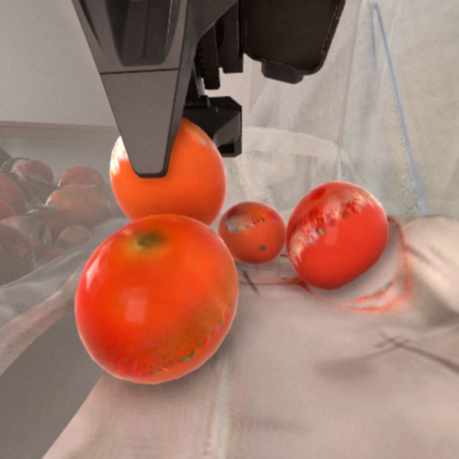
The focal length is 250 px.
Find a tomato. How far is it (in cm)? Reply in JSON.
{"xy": [339, 245], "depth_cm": 11.9}
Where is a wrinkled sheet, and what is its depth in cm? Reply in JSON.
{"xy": [35, 323], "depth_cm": 6.9}
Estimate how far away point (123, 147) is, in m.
0.095
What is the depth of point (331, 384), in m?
0.071
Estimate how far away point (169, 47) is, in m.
0.083
